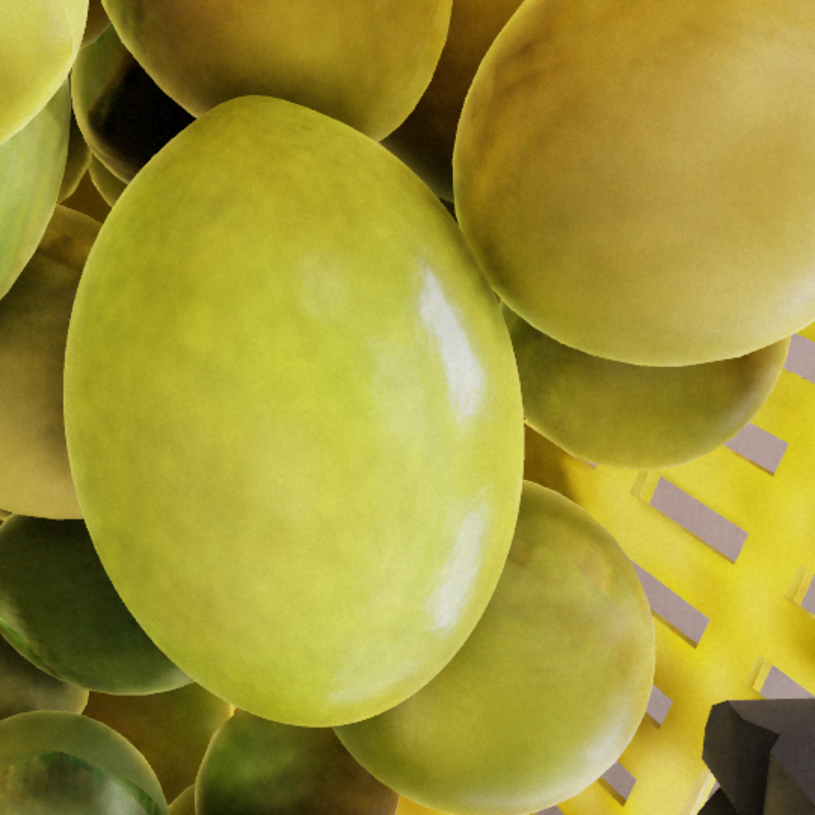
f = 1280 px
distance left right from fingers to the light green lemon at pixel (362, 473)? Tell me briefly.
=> 19 millimeters to the right.
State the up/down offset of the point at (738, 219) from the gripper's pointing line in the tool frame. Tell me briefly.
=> I'd say 37 millimeters up.
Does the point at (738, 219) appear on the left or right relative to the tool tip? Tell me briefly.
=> Hmm, right.
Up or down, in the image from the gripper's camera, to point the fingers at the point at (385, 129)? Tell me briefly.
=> Up.
